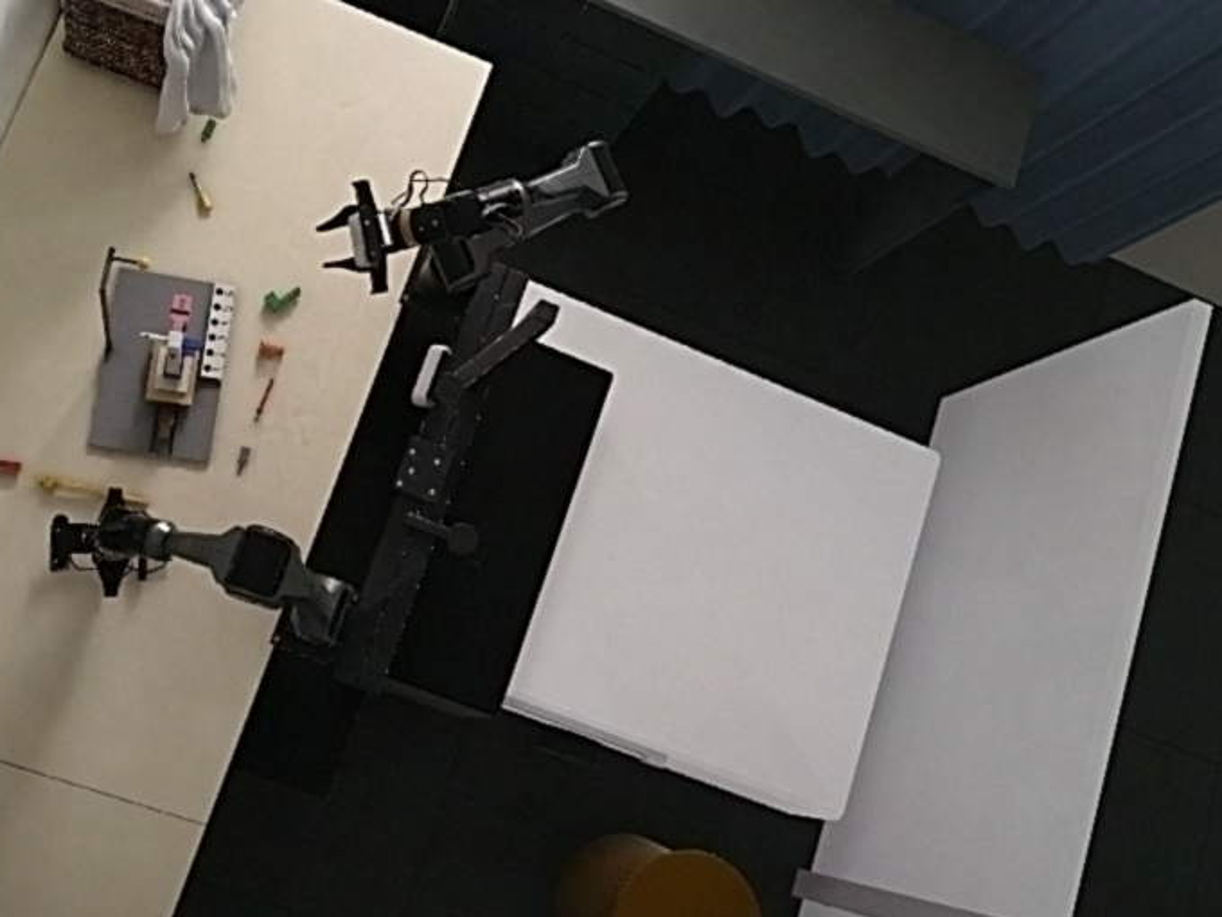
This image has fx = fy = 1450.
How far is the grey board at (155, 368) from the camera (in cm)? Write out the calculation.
True size ≈ 29.8 cm
Edge pixels: (142, 452), (170, 275)
Size in the image = √((170 − 142)² + (452 − 275)²) = 179 px
Depth = focal length × true size ÷ size in the image = 1450 × 29.8 ÷ 179 = 241.4 cm
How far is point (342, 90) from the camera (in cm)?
251.8
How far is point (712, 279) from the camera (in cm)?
344.8
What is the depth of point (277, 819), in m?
3.005
